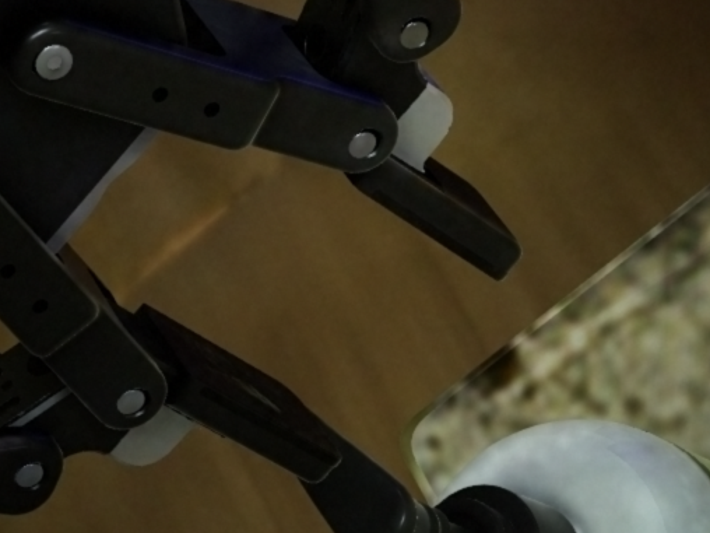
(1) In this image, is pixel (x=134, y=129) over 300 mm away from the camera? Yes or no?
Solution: yes
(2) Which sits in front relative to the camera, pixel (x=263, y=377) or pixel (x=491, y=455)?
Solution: pixel (x=263, y=377)
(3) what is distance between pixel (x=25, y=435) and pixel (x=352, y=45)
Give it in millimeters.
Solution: around 77 mm
